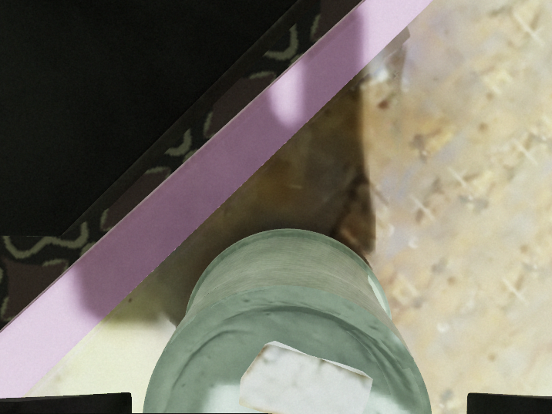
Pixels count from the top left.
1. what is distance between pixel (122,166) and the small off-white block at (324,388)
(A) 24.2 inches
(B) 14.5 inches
(A) 24.2 inches
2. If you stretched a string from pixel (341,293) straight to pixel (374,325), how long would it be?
0.5 inches
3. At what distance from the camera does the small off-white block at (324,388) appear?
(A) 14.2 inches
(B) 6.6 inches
(B) 6.6 inches
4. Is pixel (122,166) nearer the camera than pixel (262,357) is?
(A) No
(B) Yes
(A) No
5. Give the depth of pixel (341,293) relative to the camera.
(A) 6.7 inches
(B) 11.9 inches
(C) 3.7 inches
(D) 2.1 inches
(A) 6.7 inches
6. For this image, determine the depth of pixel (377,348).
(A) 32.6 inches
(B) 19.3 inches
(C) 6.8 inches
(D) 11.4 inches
(C) 6.8 inches
